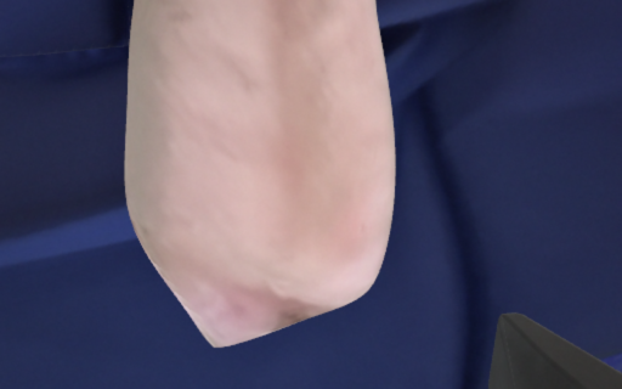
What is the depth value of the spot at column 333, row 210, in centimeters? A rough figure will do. 12 centimeters
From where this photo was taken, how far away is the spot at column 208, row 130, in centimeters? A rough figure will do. 13 centimeters
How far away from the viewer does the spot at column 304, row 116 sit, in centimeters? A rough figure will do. 13 centimeters
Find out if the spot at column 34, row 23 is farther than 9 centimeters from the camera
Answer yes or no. yes
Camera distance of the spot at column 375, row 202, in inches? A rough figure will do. 5 inches
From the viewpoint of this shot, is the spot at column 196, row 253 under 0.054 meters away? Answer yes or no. no
